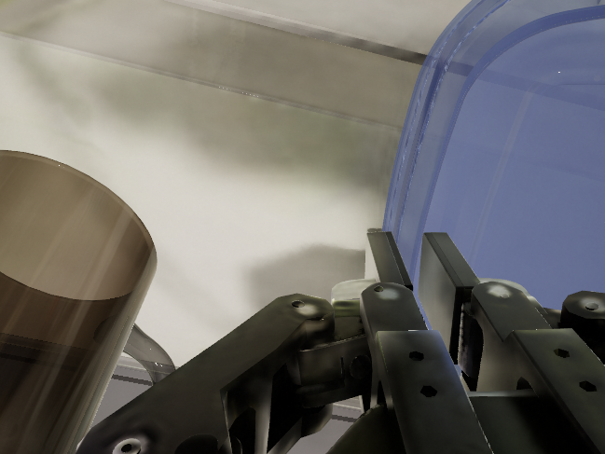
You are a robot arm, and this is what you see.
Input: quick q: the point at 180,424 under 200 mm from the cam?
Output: Yes.
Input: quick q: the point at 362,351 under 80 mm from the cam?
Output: No.
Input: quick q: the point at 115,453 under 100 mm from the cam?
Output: Yes.
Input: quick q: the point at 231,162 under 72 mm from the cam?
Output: No.
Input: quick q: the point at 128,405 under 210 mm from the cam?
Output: Yes.
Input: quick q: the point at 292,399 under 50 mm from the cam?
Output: No.
